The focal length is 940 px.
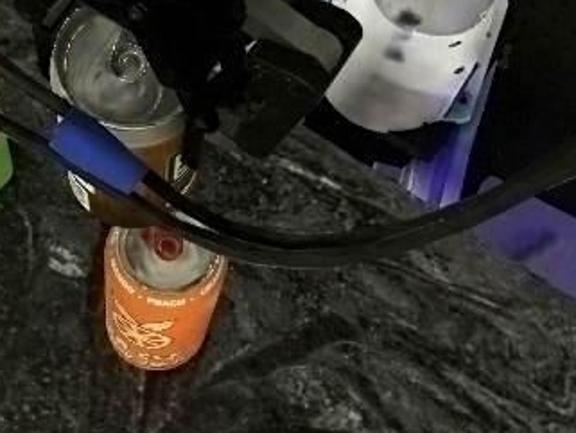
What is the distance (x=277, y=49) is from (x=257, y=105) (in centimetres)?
4.9

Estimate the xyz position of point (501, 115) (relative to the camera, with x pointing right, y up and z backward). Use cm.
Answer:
(22.5, 10.5, -101.9)

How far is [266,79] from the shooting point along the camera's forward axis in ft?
0.894

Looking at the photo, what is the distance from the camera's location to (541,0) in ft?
3.548

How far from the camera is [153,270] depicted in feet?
1.572

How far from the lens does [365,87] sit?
86.9 cm

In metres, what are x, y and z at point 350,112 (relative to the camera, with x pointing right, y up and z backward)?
(0.058, 0.097, -0.899)

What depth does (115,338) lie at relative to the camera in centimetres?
57.9

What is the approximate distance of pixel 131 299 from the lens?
48.2cm

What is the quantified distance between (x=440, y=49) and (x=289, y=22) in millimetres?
560

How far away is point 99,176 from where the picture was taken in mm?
242

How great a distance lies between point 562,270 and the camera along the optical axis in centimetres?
95.1

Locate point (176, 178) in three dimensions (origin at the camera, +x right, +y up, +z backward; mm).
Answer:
(-45, 15, -381)

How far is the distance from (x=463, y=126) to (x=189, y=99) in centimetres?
65.7

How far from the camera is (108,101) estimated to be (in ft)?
1.093

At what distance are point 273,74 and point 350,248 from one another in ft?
0.226
